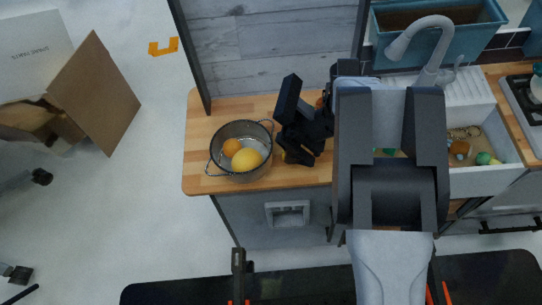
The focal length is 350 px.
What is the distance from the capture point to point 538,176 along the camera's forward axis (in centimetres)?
82.7

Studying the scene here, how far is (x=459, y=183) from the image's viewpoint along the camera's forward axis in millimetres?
784

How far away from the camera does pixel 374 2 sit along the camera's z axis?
75.1 centimetres

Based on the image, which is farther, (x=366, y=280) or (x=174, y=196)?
(x=174, y=196)

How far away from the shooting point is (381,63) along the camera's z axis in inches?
30.96

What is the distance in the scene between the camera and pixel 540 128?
745mm

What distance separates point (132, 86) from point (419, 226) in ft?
5.39

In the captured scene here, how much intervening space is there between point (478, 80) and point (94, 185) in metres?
1.37

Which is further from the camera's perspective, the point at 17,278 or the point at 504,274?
the point at 17,278

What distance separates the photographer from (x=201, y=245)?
126.5cm

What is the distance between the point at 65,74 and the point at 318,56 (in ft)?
2.91

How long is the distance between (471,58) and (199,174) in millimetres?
659

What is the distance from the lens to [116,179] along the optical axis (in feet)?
4.69

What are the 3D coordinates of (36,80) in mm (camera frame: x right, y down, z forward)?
(-881, -273, 1324)

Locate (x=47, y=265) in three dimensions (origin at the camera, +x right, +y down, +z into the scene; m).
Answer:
(-0.806, 0.407, 1.266)

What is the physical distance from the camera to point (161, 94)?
1644 millimetres

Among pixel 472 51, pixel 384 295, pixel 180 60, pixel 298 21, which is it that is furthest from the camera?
pixel 180 60
